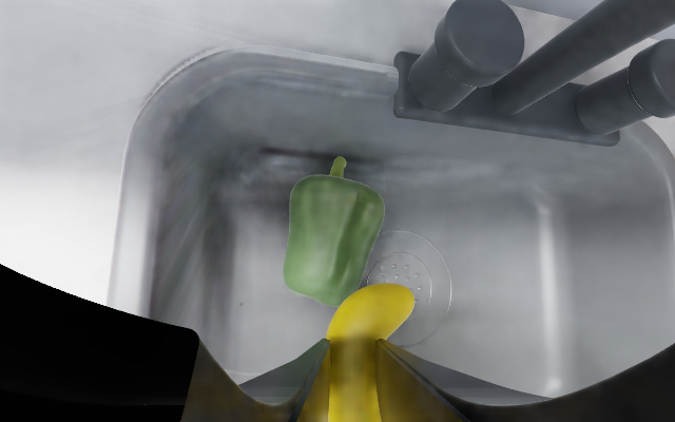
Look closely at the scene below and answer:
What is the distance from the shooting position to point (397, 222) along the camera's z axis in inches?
7.39

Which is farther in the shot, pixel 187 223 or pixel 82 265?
pixel 187 223

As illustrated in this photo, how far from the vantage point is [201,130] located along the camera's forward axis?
12.4cm

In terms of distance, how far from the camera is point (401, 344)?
0.585ft

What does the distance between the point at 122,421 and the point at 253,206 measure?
5.55 inches

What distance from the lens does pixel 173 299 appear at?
0.381ft

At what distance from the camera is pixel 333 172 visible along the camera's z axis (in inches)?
6.22

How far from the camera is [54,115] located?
0.343ft

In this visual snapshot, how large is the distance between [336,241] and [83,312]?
12.1cm

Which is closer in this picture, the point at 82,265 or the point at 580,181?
the point at 82,265

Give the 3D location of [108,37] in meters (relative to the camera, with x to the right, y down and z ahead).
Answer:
(-0.079, -0.060, 0.111)

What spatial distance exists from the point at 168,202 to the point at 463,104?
0.118 m

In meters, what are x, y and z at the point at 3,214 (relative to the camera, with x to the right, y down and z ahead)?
(-0.101, 0.001, 0.098)

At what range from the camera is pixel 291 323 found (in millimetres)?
167

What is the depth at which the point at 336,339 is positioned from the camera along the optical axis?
10.9 centimetres

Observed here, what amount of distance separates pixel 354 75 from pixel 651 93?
106 mm

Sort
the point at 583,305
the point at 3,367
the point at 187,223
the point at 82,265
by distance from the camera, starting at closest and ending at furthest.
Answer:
the point at 3,367
the point at 82,265
the point at 187,223
the point at 583,305
